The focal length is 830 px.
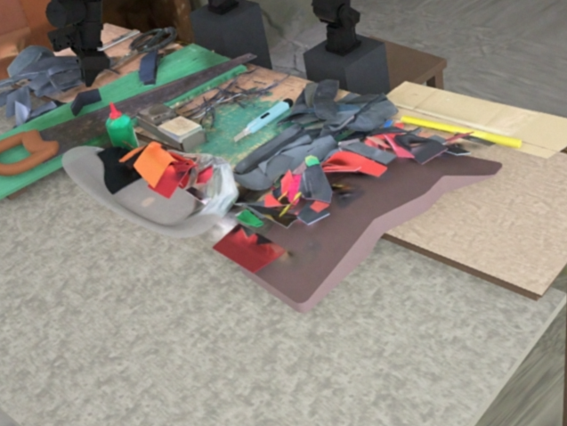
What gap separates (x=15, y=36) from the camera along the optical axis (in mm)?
3016

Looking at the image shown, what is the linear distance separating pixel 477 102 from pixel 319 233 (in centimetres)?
50.8

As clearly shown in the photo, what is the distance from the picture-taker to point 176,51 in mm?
2064

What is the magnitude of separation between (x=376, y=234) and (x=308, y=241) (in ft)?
0.378

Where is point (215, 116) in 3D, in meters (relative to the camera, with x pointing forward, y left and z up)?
(1.793, 0.147, 0.210)

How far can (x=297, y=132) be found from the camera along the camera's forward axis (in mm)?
1663

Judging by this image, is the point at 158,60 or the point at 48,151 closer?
the point at 48,151

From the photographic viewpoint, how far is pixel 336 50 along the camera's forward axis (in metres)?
1.916

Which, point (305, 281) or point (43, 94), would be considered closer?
point (305, 281)

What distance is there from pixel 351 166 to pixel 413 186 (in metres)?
0.116

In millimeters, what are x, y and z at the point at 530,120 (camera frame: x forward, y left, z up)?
(1591, -483, 179)

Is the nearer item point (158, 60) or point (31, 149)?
point (31, 149)

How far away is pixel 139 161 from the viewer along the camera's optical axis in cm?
160.3

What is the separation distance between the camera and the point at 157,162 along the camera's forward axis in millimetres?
1596

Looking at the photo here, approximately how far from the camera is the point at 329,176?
5.023 feet

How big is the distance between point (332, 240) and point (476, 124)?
1.432 feet

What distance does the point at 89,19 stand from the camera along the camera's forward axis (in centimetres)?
178.0
